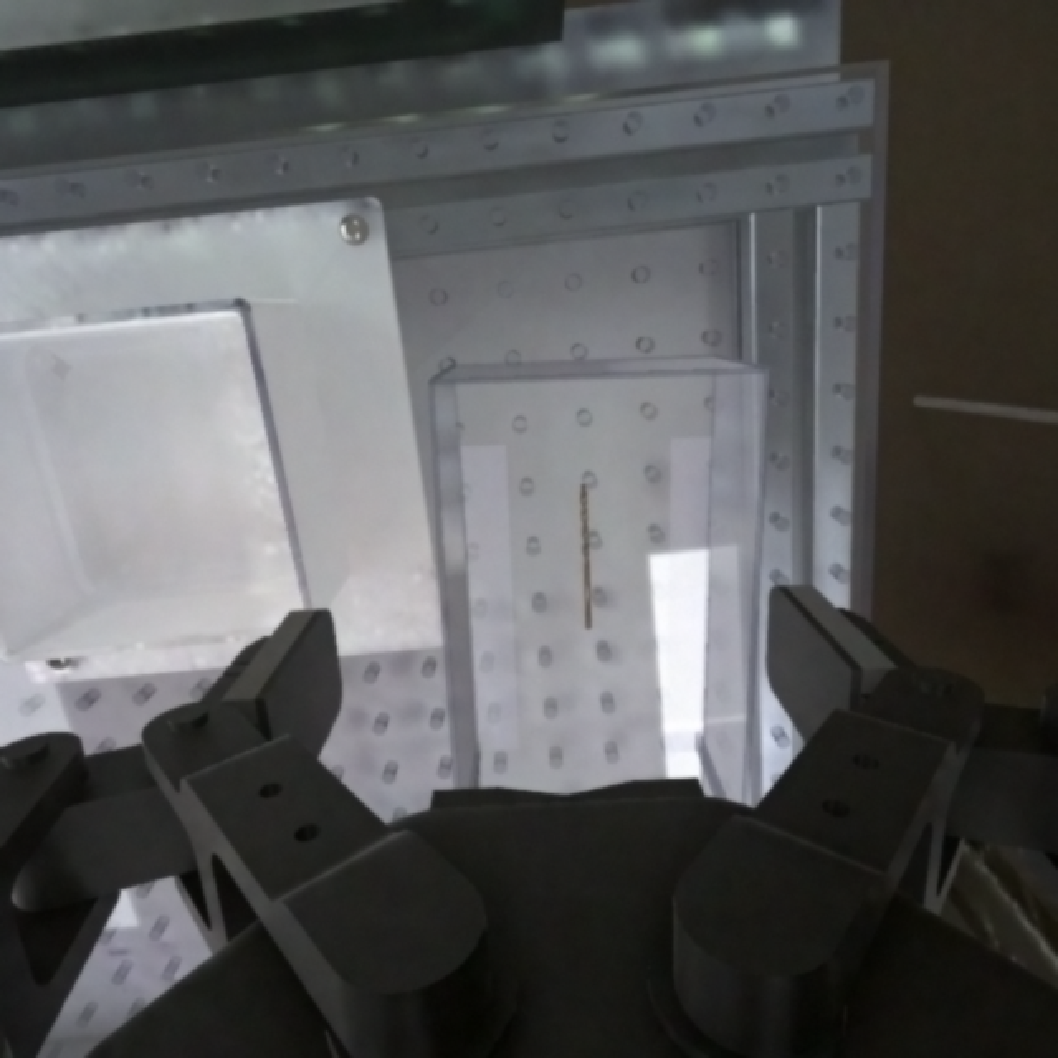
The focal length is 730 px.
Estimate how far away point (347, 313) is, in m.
0.265
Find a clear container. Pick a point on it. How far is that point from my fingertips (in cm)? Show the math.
Where the fingertips would meet: at (550, 629), depth ~ 15.1 cm
Clear container: at (667, 543), depth ~ 29.1 cm
Ahead = object depth - fingertip depth = 29.1 - 15.1 = 14.0 cm
Right of the fingertips ~ 5.0 cm
Down from the fingertips ~ -1.5 cm
Straight-line distance = sqrt(ahead**2 + right**2 + down**2) = sqrt(14.0**2 + 5.0**2 + (-1.5)**2) = 14.9 cm
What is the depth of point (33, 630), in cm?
25.8
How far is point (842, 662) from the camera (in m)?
0.109
